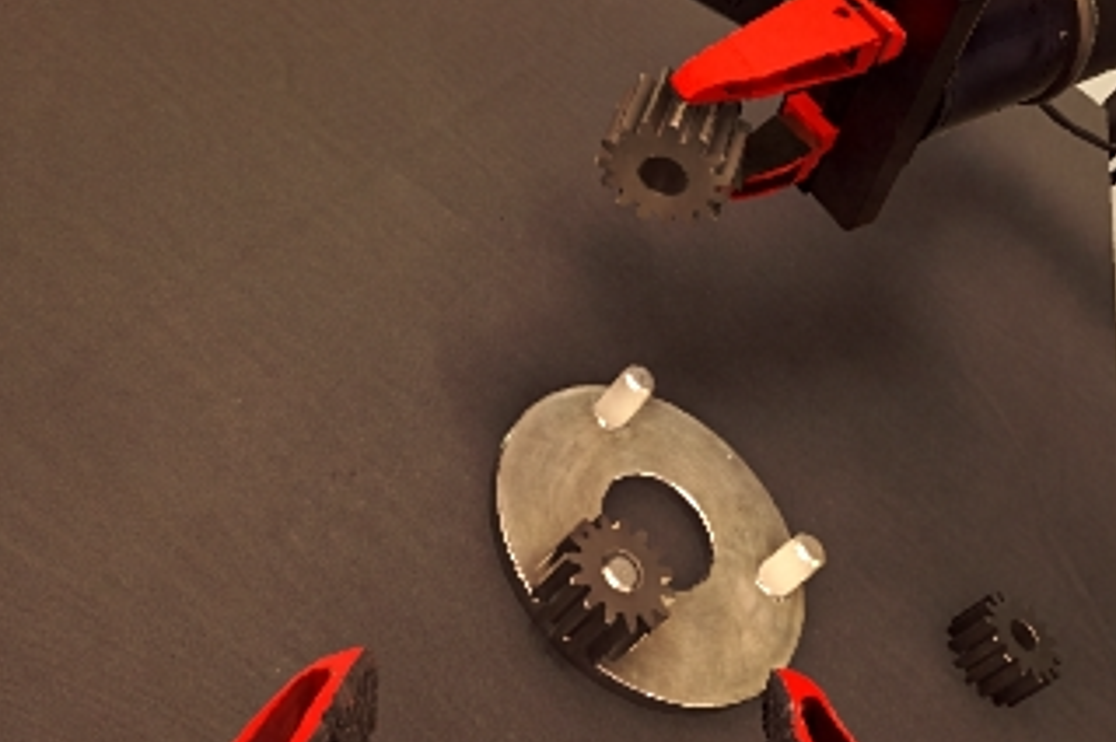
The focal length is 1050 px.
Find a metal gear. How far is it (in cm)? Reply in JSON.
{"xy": [708, 138], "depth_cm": 30.9}
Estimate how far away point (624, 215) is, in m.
0.555
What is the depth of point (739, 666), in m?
0.382
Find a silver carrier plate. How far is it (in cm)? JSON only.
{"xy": [725, 624], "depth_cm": 39.2}
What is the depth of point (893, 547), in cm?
48.8
